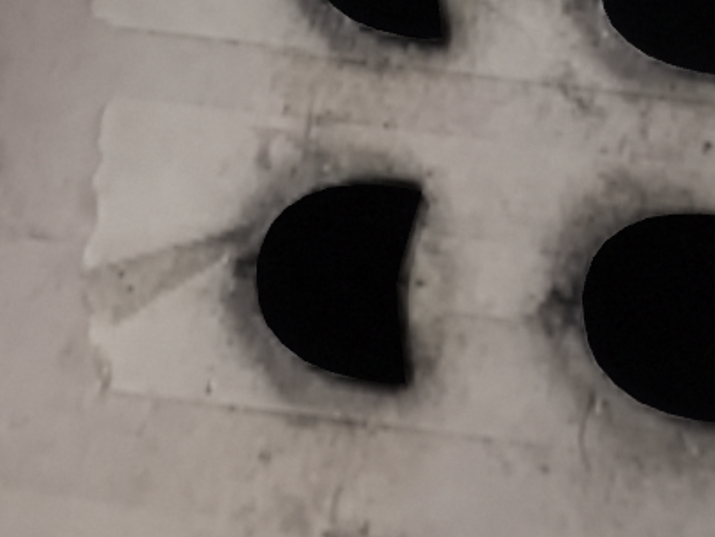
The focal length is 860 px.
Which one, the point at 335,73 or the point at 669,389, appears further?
the point at 335,73

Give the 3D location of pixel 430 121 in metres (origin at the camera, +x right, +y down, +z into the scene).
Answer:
(0.020, -0.040, 0.231)

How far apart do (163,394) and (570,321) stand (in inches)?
4.07

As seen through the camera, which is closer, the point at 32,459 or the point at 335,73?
the point at 32,459

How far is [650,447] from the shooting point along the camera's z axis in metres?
0.21

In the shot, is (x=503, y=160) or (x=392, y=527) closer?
(x=392, y=527)

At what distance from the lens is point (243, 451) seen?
209 millimetres

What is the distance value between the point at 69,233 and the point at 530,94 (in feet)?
0.42

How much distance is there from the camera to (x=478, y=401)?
21.2cm

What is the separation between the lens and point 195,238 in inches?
8.73

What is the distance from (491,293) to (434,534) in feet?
0.20

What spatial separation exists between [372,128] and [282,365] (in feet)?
0.22

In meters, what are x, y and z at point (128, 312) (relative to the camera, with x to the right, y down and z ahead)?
(-0.058, 0.011, 0.217)

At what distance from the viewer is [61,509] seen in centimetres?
20.5

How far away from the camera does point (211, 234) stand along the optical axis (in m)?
0.22

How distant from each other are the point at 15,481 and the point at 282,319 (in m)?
0.07

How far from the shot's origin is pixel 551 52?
0.24 m

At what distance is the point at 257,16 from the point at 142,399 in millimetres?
108

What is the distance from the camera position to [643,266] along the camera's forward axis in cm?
21.9

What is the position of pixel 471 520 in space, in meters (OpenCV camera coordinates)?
(0.027, 0.060, 0.205)

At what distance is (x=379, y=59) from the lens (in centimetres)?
23.5
